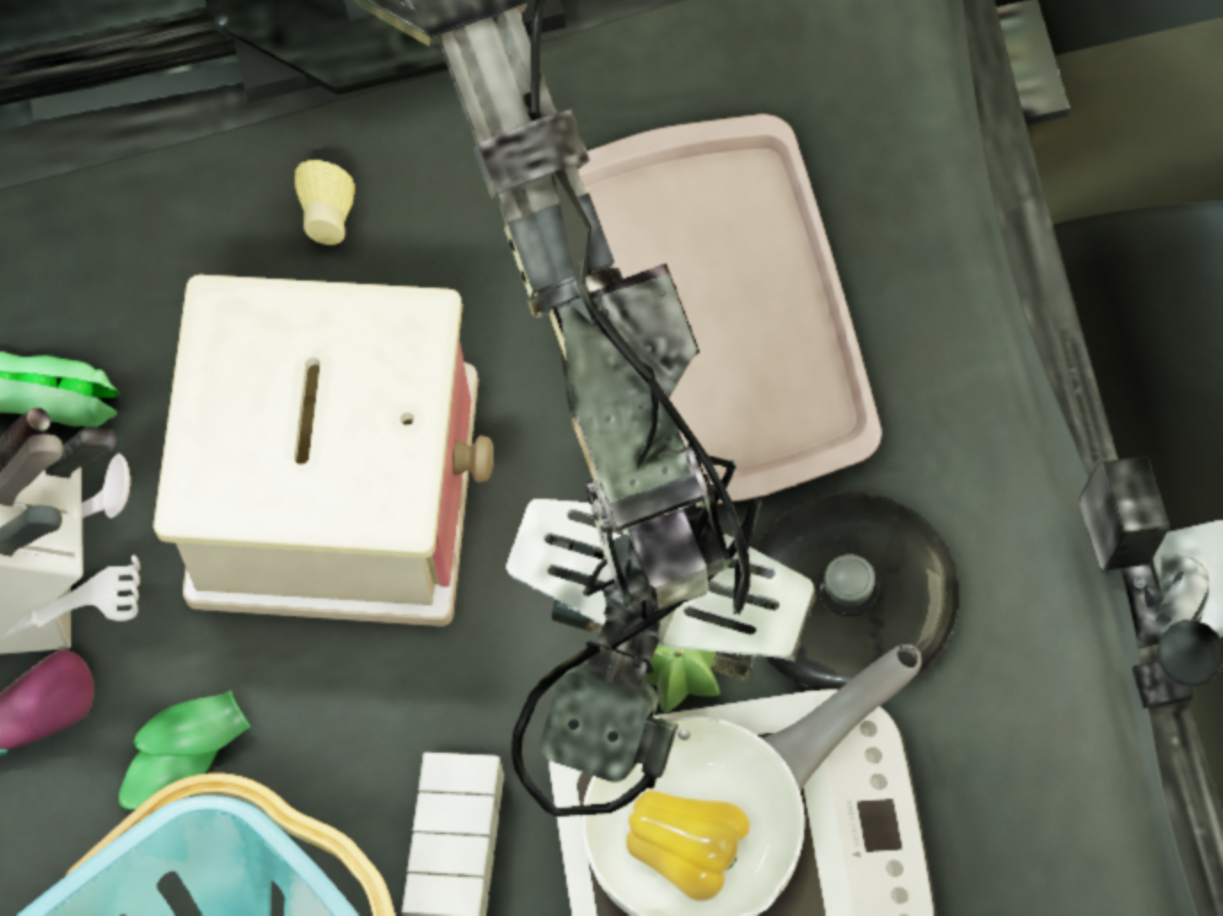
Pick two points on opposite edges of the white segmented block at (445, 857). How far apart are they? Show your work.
Actual span ≈ 4.5 cm
Opposite edges: (410, 852), (493, 864)
Span in pixels = √((493 − 410)² + (864 − 852)²) = 84 px
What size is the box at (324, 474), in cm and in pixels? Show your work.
Actual span ≈ 18.3 cm
Opposite edges: (315, 617), (338, 282)
Span in pixels = √((338 − 315)² + (617 − 282)²) = 336 px
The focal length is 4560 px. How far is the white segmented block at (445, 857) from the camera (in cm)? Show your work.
Distance from the camera = focal length × actual span / span in pixels = 4560 × 4.5 / 84 = 244.3 cm
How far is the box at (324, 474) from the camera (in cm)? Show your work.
Distance from the camera = focal length × actual span / span in pixels = 4560 × 18.3 / 336 = 248.4 cm
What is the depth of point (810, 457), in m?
2.457
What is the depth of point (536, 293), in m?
2.165
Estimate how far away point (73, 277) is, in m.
2.548
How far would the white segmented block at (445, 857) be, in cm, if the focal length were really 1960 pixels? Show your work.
Distance from the camera = focal length × actual span / span in pixels = 1960 × 4.5 / 84 = 105.0 cm
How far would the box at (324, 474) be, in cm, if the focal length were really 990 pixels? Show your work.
Distance from the camera = focal length × actual span / span in pixels = 990 × 18.3 / 336 = 53.9 cm
